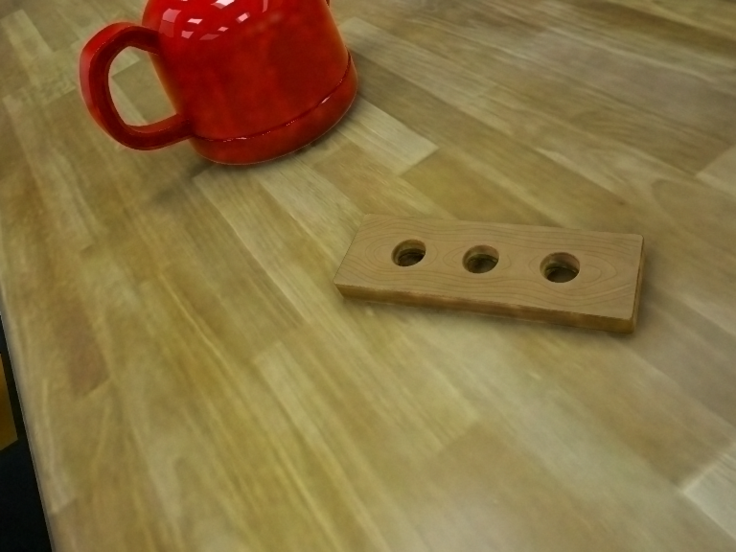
[INFO] measured depth of the red teapot at (267, 92) (inches): 12.4
[INFO] the brown flat block at (362, 275) distance from lens (inches): 9.9
[INFO] the surface at (177, 66)/the surface at (2, 401) farther from lens: surface at (2, 401)
